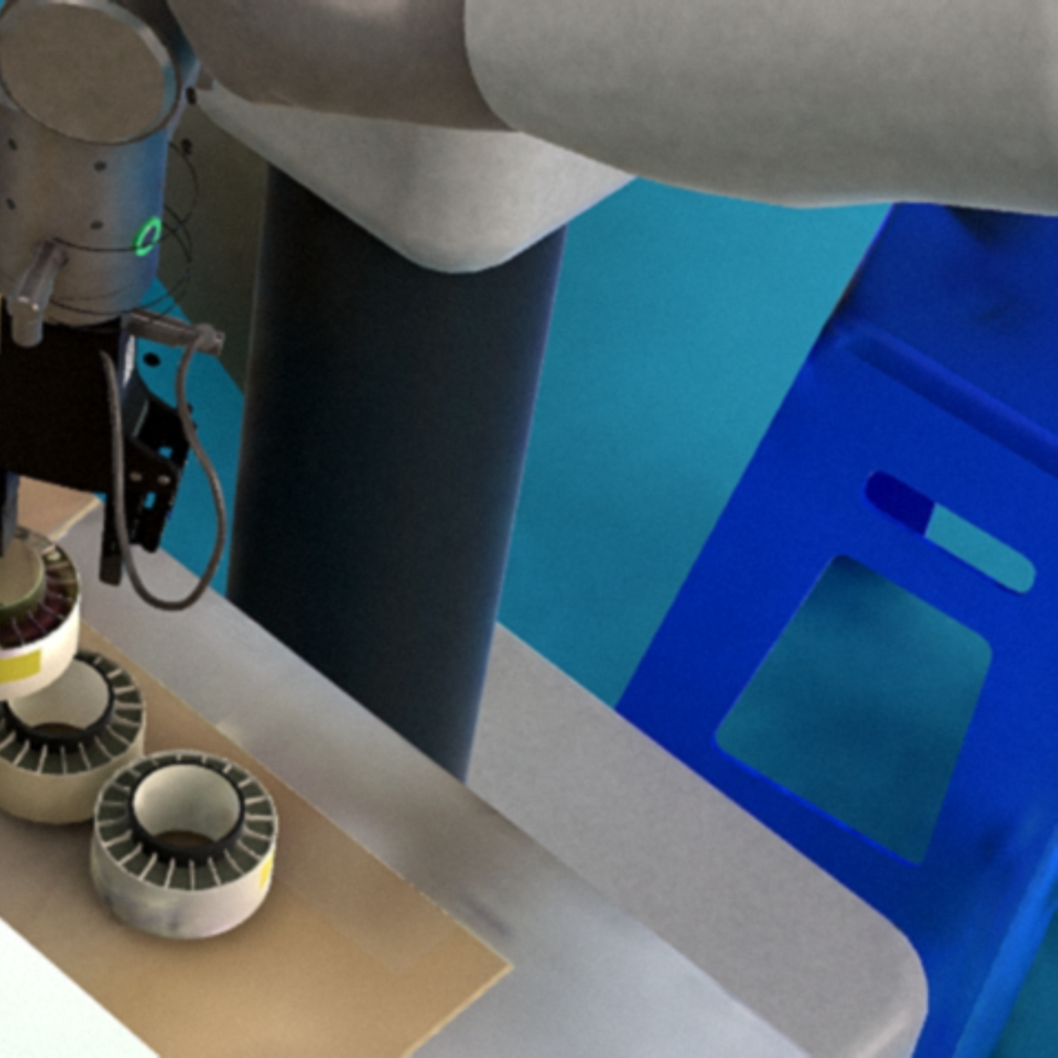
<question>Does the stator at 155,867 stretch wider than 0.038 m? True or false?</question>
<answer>true</answer>
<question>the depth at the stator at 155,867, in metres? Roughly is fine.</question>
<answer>1.2 m</answer>
